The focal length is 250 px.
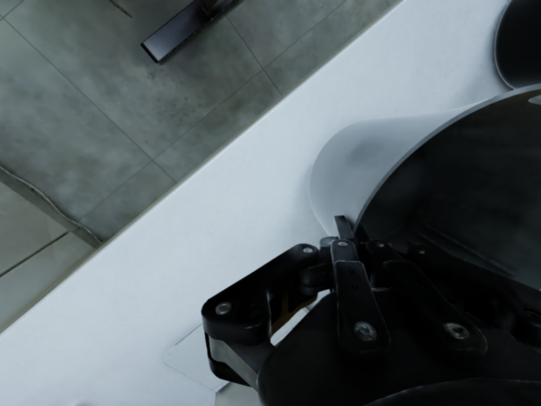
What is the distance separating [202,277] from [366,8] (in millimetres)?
1218

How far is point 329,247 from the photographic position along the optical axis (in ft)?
0.412

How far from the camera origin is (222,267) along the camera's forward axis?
331 millimetres

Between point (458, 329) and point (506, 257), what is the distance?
0.612ft

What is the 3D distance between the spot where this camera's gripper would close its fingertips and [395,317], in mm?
90

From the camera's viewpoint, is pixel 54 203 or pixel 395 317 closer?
pixel 395 317

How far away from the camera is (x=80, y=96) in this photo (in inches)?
40.24

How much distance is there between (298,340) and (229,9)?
118.3 cm

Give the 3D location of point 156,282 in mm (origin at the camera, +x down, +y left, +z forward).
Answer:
(98, 135, 329)

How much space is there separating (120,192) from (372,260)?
1.224 meters

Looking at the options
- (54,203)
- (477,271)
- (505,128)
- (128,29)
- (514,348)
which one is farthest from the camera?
(54,203)

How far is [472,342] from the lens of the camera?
5.7cm

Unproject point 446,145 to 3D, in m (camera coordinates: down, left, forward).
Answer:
(-0.056, -0.174, 0.221)

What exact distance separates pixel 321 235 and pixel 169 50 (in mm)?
972

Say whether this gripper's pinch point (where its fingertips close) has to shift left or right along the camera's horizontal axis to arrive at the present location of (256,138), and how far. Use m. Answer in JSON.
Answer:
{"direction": "left", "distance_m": 0.064}

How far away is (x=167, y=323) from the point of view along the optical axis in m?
0.349

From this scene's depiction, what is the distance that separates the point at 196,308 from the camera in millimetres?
347

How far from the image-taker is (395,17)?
0.842 ft

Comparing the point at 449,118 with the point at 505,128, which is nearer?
the point at 449,118

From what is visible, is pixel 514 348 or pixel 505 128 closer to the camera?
pixel 514 348

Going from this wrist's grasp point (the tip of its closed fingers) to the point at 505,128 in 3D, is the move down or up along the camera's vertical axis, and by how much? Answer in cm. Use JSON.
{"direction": "up", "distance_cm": 6.9}

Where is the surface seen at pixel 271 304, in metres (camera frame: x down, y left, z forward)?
(0.043, -0.002, 0.106)

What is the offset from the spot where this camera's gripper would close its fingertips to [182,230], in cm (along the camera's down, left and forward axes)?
(1.5, 15.0, 14.8)

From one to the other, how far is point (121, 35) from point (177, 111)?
0.966ft

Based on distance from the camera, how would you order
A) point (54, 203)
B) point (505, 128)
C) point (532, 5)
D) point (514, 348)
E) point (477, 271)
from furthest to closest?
point (54, 203)
point (532, 5)
point (505, 128)
point (477, 271)
point (514, 348)

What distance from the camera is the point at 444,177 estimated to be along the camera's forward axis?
0.806 feet

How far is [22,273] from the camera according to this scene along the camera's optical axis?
83.2cm
